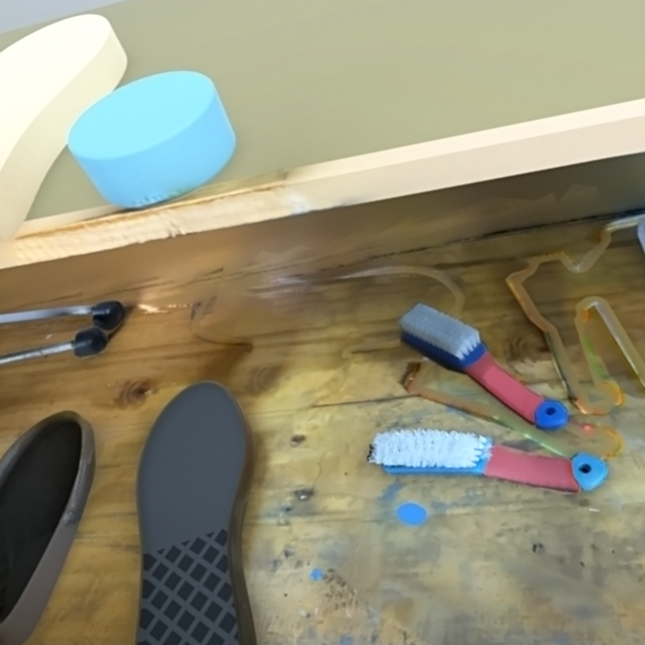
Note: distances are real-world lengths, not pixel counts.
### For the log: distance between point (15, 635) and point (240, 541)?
It's about 178 millimeters.

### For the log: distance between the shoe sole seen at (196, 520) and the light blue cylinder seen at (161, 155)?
It's about 295 millimeters.

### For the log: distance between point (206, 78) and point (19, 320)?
It's about 487 millimeters.

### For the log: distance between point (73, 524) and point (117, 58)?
It's about 374 millimeters.

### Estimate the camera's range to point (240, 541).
That's 407 millimeters.

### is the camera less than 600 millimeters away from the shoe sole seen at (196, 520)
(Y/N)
Y

